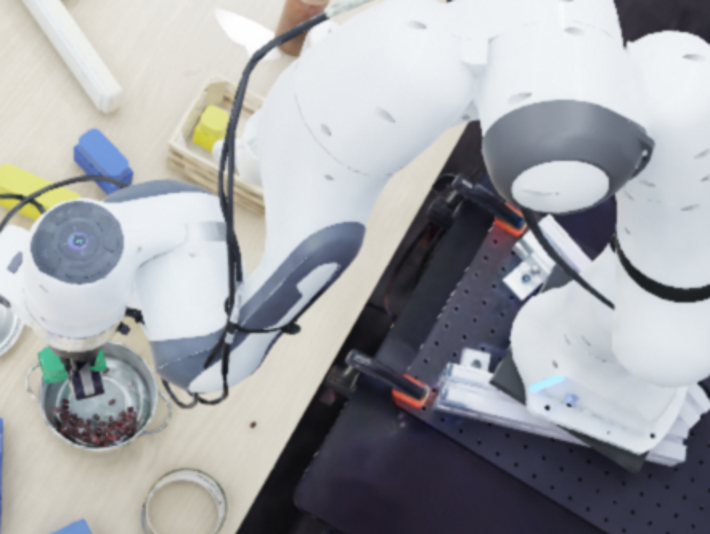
What depth would a depth sensor at the camera report for the white power strip at [98, 89] (m)?
Answer: 1.56 m
Of the two, point [598, 5] and point [307, 333], which one is farther back?
Answer: point [307, 333]
Need to know the nearer one: point [567, 417] or point [297, 208].
Answer: point [297, 208]
